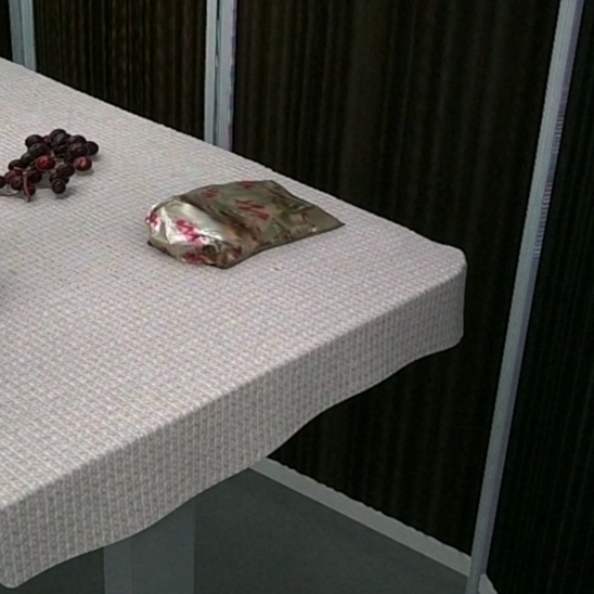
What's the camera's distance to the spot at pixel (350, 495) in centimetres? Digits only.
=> 181
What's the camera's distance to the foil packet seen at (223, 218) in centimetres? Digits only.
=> 118
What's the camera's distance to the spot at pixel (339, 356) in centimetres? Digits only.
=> 107
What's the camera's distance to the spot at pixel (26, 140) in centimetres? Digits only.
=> 134
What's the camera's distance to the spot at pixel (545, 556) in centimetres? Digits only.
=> 149
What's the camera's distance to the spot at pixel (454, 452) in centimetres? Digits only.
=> 165
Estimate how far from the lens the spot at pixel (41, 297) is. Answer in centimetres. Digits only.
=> 108
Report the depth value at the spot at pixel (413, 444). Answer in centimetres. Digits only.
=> 170
